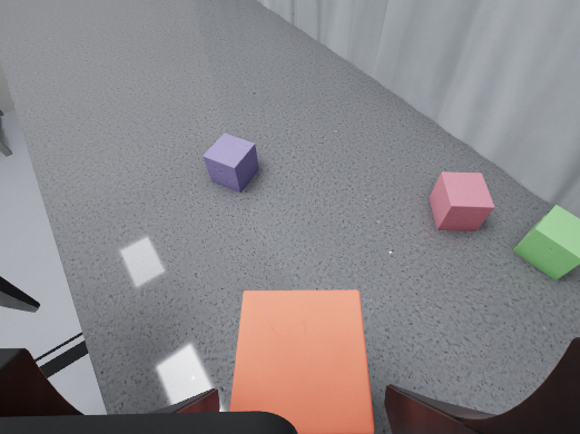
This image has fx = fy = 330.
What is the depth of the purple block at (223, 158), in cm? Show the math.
True span: about 8.0 cm
Edges: (205, 151), (257, 172)
Span in the image = sqrt((257 - 205)^2 + (172 - 151)^2) = 56 px
Depth = focal length * true span / span in the image = 330 * 8.0 / 56 = 47.1 cm
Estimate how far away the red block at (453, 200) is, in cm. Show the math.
True span: about 8.0 cm
Edges: (429, 200), (493, 202)
Span in the image = sqrt((493 - 429)^2 + (202 - 200)^2) = 64 px
Depth = focal length * true span / span in the image = 330 * 8.0 / 64 = 41.2 cm
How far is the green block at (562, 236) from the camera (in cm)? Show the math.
True span: about 7.3 cm
Edges: (539, 269), (576, 217)
Span in the image = sqrt((576 - 539)^2 + (269 - 217)^2) = 64 px
Depth = focal length * true span / span in the image = 330 * 7.3 / 64 = 37.6 cm
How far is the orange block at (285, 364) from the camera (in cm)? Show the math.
True span: about 5.4 cm
Edges: (234, 365), (367, 364)
Span in the image = sqrt((367 - 234)^2 + (365 - 364)^2) = 133 px
Depth = focal length * true span / span in the image = 330 * 5.4 / 133 = 13.4 cm
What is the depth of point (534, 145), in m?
0.438
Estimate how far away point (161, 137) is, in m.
0.540
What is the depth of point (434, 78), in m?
0.525
